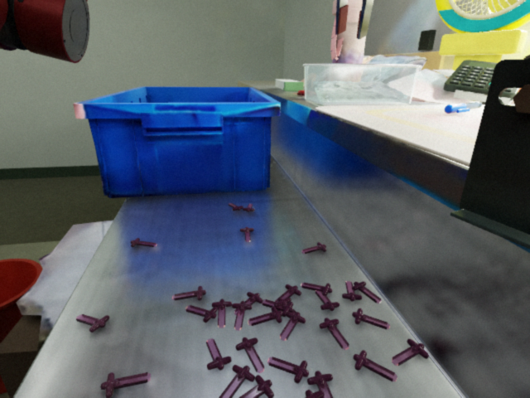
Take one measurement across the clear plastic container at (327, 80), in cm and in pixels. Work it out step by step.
Physical span ≈ 18.1 cm
Edges: (304, 84), (414, 84)
Apparent span = 414 − 304 = 110 px
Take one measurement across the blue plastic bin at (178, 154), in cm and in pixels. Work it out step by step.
Physical span ≈ 26.9 cm
Edges: (94, 144), (270, 135)
Apparent span = √((270 − 94)² + (144 − 135)²) = 176 px
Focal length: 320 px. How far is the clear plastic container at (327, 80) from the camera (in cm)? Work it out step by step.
Distance from the camera = focal length × physical span / apparent span = 320 × 18.1 / 110 = 52.7 cm
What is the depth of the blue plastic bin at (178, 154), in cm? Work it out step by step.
Distance from the camera = focal length × physical span / apparent span = 320 × 26.9 / 176 = 48.9 cm
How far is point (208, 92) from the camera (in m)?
0.862
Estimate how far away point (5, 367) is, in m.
0.614
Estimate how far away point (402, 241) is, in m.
0.273
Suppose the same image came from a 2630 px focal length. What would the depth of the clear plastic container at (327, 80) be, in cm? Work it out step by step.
Distance from the camera = focal length × physical span / apparent span = 2630 × 18.1 / 110 = 432.8 cm
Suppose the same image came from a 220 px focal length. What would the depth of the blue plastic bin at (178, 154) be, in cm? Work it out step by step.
Distance from the camera = focal length × physical span / apparent span = 220 × 26.9 / 176 = 33.6 cm
